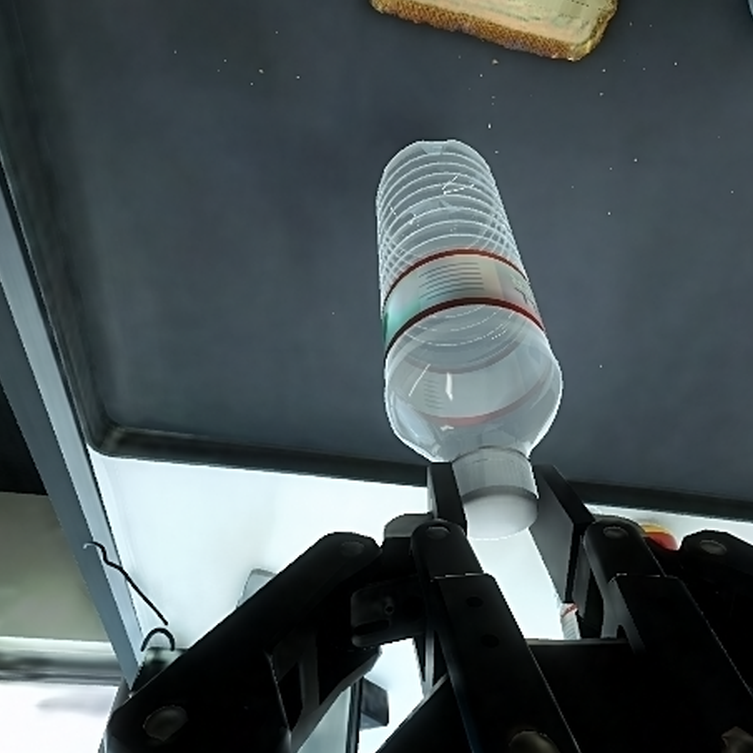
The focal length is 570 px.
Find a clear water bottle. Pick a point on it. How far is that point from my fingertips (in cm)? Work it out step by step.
Where the fingertips would meet: pixel (489, 492), depth ≈ 16.9 cm
Clear water bottle: pixel (467, 290), depth ≈ 18.6 cm
Ahead = object depth - fingertip depth = 18.6 - 16.9 = 1.7 cm
Right of the fingertips ≈ -0.4 cm
Down from the fingertips ≈ -6.3 cm
Total distance = √(ahead² + right² + down²) = √(1.7² + (-0.4)² + (-6.3)²) = 6.5 cm
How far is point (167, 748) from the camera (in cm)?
7.2
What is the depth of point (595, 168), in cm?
30.5
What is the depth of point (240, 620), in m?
0.09
